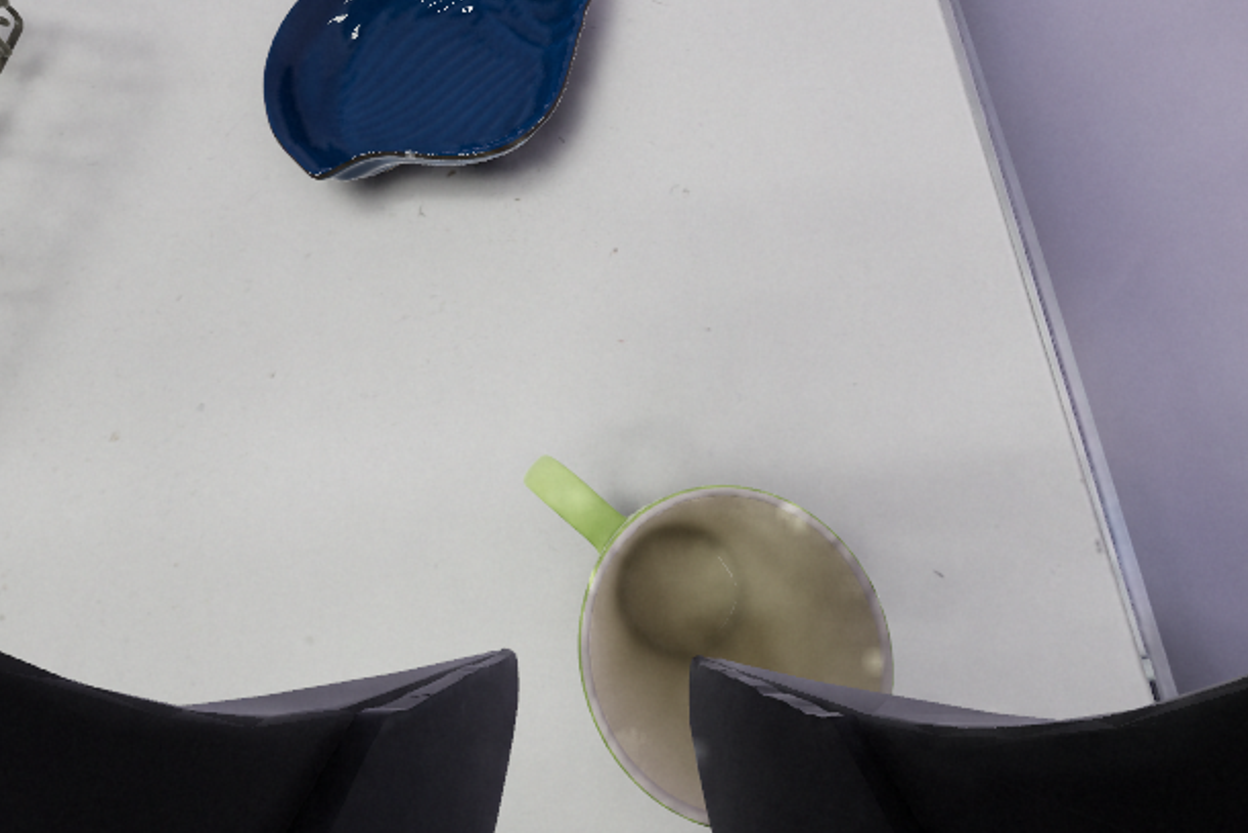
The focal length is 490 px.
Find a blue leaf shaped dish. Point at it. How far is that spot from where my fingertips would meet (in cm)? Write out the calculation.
Where the fingertips would meet: pixel (607, 644), depth: about 9.1 cm
Blue leaf shaped dish: pixel (485, 11), depth: about 30.2 cm
Forward = object depth - fingertip depth = 30.2 - 9.1 = 21.1 cm
Right of the fingertips: about -7.3 cm
Down from the fingertips: about -28.0 cm
Straight-line distance = sqrt(forward^2 + right^2 + down^2) = sqrt(21.1^2 + (-7.3)^2 + (-28.0)^2) = 35.8 cm
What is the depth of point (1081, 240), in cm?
29.3
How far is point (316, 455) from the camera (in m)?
0.244
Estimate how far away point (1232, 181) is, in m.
0.222
